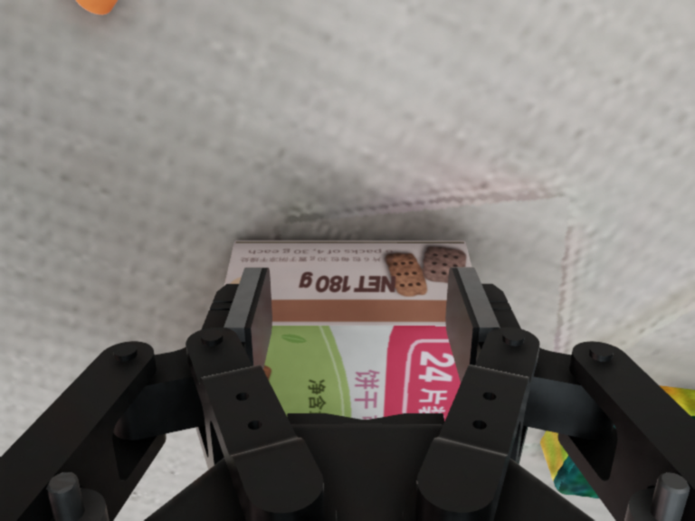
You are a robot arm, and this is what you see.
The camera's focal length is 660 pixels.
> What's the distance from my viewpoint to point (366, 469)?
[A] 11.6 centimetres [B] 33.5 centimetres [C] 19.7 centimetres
A
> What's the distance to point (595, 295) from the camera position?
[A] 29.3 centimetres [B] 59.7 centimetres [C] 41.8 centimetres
A
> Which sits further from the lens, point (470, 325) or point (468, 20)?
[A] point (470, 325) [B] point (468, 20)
B
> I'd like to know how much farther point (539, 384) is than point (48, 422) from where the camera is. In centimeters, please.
2.3 centimetres
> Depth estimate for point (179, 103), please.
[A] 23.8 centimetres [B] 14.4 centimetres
A
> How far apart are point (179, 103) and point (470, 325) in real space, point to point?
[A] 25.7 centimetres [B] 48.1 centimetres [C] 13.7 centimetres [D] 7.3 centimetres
C
